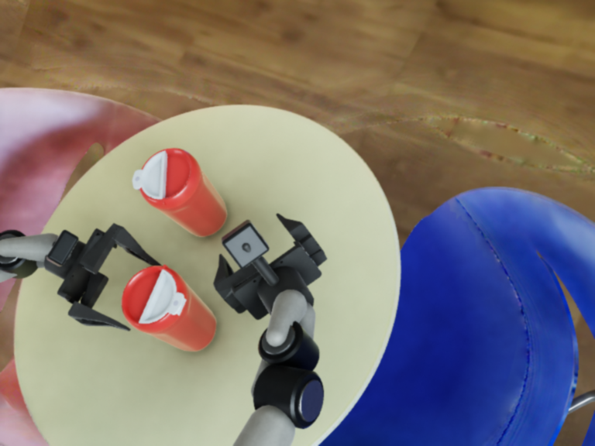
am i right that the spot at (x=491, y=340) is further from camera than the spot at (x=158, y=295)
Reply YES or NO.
YES

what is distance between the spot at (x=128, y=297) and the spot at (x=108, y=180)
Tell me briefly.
About 0.32 meters apart.

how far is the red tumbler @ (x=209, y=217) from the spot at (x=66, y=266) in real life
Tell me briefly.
Approximately 0.21 meters.

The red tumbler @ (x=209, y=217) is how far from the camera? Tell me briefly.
1.28 meters.

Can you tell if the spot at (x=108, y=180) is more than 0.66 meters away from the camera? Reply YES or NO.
YES

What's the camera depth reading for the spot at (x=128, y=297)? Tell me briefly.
1.17 meters.

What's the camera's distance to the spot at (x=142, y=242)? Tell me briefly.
I'd estimate 1.37 meters.

